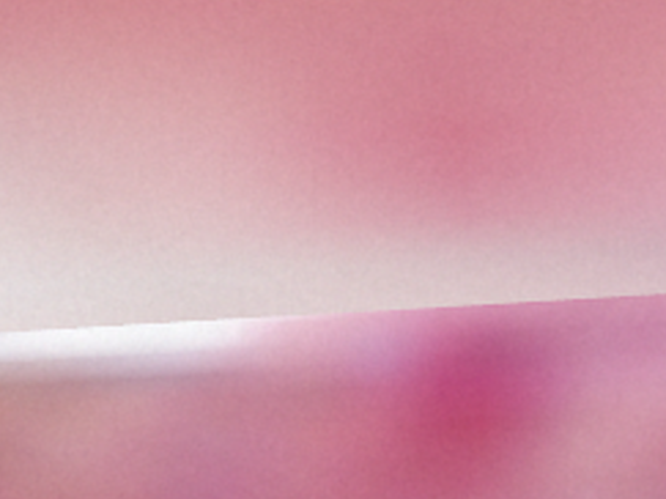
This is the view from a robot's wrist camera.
What depth does the camera see the surface at (124, 497) at? Use a full sentence. Measured from the camera, the surface at (124, 497) is 11.5 cm away.
So how far away from us is the surface at (439, 122) in this picture? Use a full sentence. The scene depth at the surface at (439, 122) is 11.8 cm.
Find the distance between the surface at (393, 398) and the camera. Use a full sentence. The camera is separated from the surface at (393, 398) by 10.9 cm.
How far back from the lens is the surface at (431, 261)? Use a full sentence. Along the camera's viewing axis, the surface at (431, 261) is 10.7 cm out.
how far away is the surface at (15, 212) from the surface at (124, 497)
Use a full sentence. The actual distance between the surface at (124, 497) and the surface at (15, 212) is close to 2.1 cm.
Distance of the surface at (72, 319) from the lens? Use a full sentence. From where the picture was taken, the surface at (72, 319) is about 10.5 cm away.
